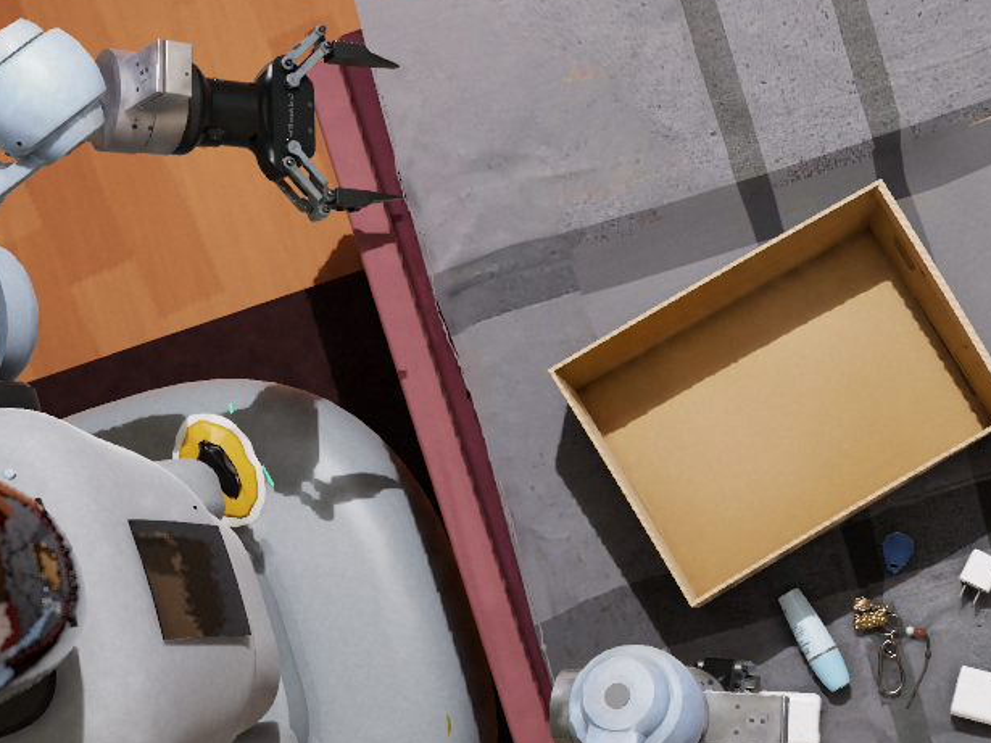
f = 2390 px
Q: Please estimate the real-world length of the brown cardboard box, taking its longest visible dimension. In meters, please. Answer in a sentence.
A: The longest side of the brown cardboard box is approximately 0.32m.
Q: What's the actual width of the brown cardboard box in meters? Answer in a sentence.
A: Edge to edge, the brown cardboard box spans 0.22m.
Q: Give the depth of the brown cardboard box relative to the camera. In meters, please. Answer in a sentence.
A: In this image, the depth of the brown cardboard box is roughly 2.00m.
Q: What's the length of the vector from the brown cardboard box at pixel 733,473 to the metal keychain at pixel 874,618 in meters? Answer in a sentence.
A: Measured point to point, the brown cardboard box at pixel 733,473 and the metal keychain at pixel 874,618 are 0.17m apart.
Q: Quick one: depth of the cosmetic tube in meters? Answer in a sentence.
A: The camera's distance to the cosmetic tube comes out to 1.97m.
